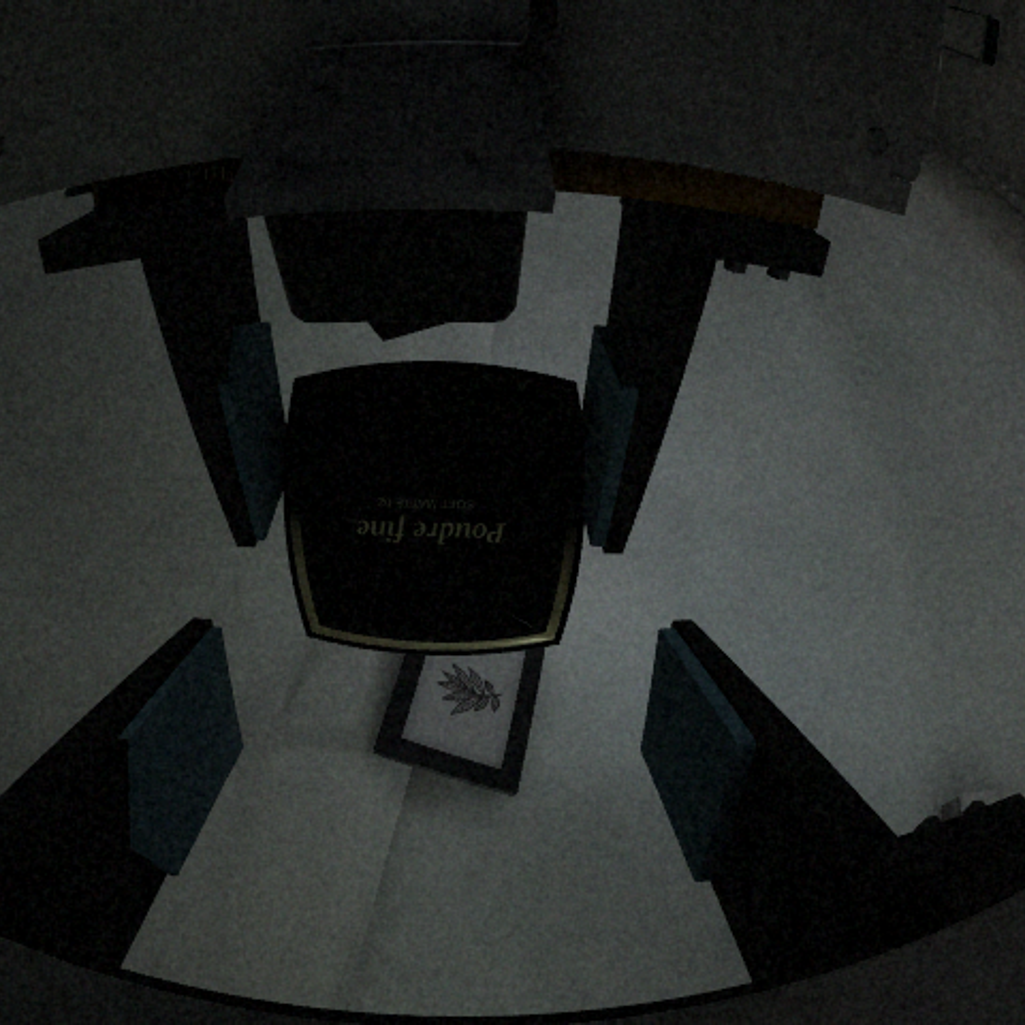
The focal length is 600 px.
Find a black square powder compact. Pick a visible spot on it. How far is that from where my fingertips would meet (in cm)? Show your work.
Where the fingertips would meet: pixel (439, 698), depth ≈ 11.1 cm
Black square powder compact: pixel (477, 470), depth ≈ 12.8 cm
Ahead = object depth - fingertip depth = 12.8 - 11.1 = 1.7 cm
Right of the fingertips ≈ 0.7 cm
Down from the fingertips ≈ -4.4 cm
Total distance = √(ahead² + right² + down²) = √(1.7² + 0.7² + (-4.4)²) = 4.8 cm
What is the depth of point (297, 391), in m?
0.129
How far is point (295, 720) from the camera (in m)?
0.317
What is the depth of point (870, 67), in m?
0.054
